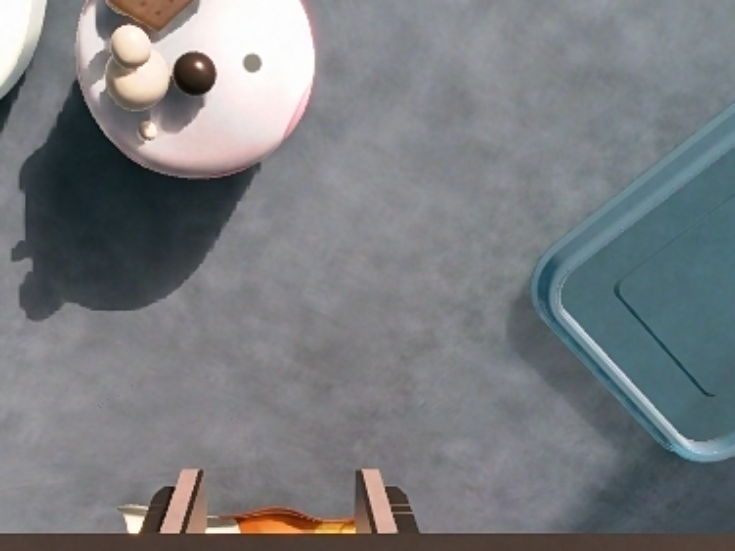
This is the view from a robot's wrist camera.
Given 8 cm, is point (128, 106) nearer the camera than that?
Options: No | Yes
No
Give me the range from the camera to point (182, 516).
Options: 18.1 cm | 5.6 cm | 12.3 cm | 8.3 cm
18.1 cm
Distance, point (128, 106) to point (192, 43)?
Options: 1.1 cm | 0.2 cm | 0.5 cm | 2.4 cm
2.4 cm
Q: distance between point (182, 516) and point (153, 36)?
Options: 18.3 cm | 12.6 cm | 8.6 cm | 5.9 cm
12.6 cm
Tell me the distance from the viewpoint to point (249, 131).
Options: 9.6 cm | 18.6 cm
18.6 cm
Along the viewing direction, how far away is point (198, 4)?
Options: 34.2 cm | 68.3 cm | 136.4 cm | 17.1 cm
17.1 cm
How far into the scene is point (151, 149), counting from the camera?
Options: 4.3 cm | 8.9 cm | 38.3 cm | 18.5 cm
18.5 cm
